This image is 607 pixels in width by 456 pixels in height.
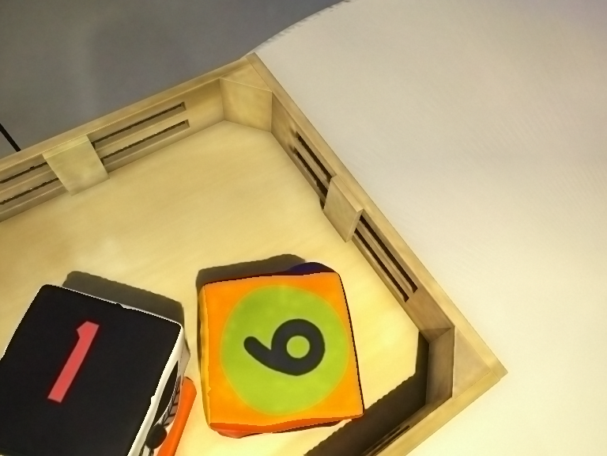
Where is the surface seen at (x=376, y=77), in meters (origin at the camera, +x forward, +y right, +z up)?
(0.429, 0.066, 0.134)

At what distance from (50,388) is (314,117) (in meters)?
0.279

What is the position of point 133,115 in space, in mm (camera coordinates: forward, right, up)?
(329, -117, 77)

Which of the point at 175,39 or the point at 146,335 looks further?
the point at 175,39

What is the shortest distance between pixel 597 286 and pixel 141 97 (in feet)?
2.328

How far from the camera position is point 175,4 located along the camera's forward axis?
2.292ft

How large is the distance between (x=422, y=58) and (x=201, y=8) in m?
0.433

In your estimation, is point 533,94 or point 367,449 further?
point 533,94

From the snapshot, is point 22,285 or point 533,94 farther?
point 533,94

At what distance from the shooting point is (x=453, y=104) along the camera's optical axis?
0.422 metres

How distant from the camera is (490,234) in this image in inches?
14.46

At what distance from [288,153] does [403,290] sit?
140mm

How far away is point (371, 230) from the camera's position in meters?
0.324

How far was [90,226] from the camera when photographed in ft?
1.121

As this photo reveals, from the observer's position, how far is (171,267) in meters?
0.333

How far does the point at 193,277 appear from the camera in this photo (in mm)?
331

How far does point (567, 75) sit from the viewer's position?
0.448 meters
